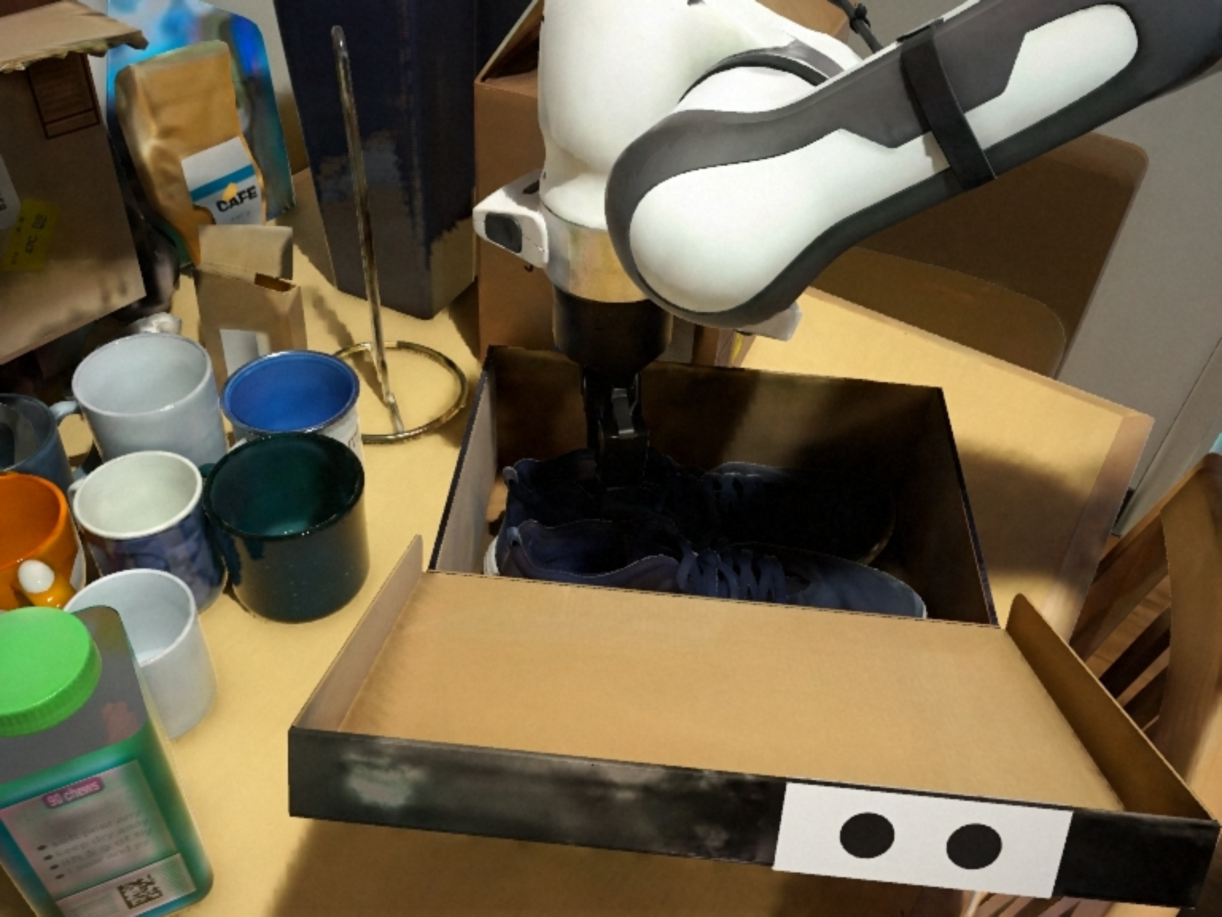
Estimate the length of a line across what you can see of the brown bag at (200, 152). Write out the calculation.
Physical size ≈ 9.4 cm
Edge pixels: (135, 170), (245, 141)
Size in the image = √((245 - 135)² + (170 - 141)²) = 114 px
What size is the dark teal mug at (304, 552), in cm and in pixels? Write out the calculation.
Physical size ≈ 13.3 cm
Edge pixels: (265, 434), (326, 617)
Size in the image = √((326 - 265)² + (617 - 434)²) = 193 px
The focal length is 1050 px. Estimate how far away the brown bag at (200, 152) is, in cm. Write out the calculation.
Distance = focal length × physical size / size in the image = 1050 × 9.4 / 114 = 86.6 cm
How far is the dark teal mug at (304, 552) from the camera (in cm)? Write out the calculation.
Distance = focal length × physical size / size in the image = 1050 × 13.3 / 193 = 72.4 cm
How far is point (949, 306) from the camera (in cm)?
157.8
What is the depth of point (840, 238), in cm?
43.5
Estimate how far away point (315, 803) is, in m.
0.391
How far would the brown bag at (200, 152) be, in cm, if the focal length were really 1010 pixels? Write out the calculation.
Distance = focal length × physical size / size in the image = 1010 × 9.4 / 114 = 83.3 cm
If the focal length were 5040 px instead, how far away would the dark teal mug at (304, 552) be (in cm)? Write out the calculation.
Distance = focal length × physical size / size in the image = 5040 × 13.3 / 193 = 347.3 cm
